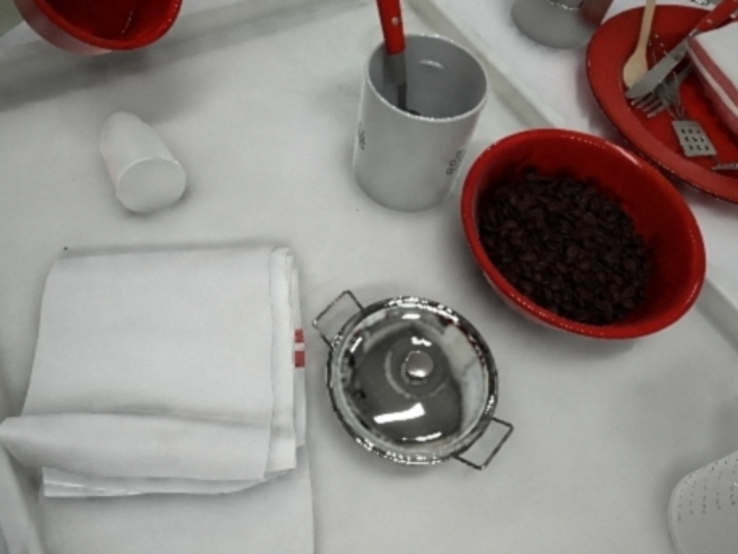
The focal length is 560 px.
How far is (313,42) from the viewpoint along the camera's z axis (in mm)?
497

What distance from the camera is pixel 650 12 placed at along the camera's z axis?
1.799 feet

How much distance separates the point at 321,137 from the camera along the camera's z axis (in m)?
0.443

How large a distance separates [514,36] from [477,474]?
0.422 metres

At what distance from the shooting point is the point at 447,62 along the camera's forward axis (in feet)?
1.260

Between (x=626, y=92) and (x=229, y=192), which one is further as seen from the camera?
(x=626, y=92)

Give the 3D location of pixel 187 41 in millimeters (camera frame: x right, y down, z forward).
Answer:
(-154, -201, 477)

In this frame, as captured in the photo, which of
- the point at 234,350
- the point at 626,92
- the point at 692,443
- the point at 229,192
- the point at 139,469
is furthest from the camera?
the point at 626,92

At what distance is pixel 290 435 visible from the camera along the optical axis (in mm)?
301

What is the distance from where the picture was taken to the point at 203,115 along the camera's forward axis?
44.0 cm

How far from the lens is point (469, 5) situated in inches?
22.13

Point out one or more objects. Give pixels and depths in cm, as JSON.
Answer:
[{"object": "red-handled utensil", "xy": [385, 15], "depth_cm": 34.6}, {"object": "white napkin", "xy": [190, 405], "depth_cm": 30.6}, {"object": "white mug", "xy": [443, 78], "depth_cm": 39.6}, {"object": "white tapered container", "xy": [136, 142], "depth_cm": 36.9}, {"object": "red bowl", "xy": [532, 147], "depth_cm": 39.9}]

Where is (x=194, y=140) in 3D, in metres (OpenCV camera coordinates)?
(-0.133, -0.103, 0.426)

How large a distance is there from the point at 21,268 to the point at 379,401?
0.803 ft

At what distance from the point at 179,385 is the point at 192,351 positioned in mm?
19

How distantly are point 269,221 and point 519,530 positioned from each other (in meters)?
0.252

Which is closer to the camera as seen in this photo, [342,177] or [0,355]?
[0,355]

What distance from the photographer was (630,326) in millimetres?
329
